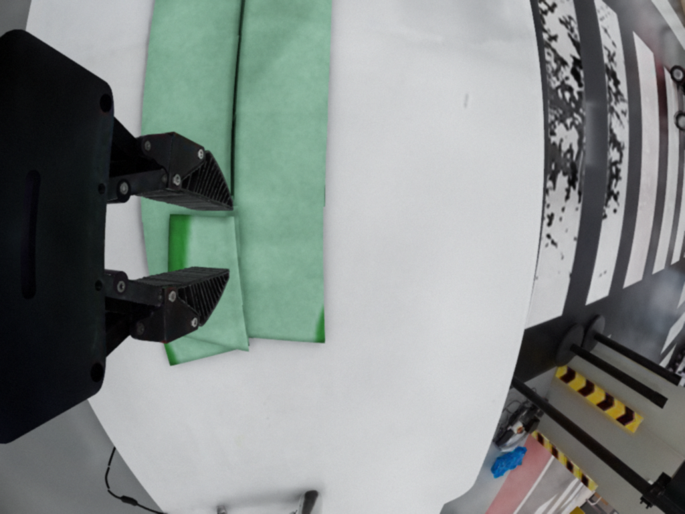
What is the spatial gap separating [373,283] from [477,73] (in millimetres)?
262

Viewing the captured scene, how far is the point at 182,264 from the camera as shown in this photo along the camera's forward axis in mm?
242

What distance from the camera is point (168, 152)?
0.109 meters

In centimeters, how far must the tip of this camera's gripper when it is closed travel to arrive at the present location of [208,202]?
4.0

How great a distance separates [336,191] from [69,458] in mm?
1925

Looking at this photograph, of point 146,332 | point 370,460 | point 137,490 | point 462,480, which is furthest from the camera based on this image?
point 137,490

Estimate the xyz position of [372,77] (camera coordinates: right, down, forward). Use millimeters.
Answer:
(28, -168, 264)

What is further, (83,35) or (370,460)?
(370,460)

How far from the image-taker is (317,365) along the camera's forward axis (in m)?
0.329

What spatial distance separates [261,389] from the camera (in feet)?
1.042

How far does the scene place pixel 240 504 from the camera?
0.363 m

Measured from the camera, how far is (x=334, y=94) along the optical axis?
0.259m

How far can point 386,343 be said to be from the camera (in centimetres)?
34.9

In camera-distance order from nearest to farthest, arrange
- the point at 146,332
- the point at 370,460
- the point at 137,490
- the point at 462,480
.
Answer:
the point at 146,332 < the point at 370,460 < the point at 462,480 < the point at 137,490

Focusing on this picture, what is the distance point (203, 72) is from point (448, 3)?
0.883 ft

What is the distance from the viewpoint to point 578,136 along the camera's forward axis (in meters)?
1.356

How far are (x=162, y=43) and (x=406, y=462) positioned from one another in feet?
2.029

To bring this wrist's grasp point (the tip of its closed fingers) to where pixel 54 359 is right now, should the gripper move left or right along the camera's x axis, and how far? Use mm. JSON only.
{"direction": "right", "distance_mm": 16}

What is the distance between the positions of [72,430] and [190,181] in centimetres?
169.0

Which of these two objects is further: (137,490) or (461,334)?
(137,490)

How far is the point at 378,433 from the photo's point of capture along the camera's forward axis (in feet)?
1.283

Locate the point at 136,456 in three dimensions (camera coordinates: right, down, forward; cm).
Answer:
(-26.5, 25.6, 29.3)

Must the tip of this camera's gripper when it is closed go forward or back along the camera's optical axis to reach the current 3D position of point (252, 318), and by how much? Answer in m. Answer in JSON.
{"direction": "forward", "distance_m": 0.099}

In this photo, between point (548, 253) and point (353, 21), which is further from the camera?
point (548, 253)

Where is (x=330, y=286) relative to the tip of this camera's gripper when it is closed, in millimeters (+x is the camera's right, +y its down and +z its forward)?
(68, 39, 125)

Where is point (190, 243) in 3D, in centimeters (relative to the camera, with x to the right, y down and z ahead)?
(-12.4, -1.1, 24.0)

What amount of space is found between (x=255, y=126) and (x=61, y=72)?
20.8cm
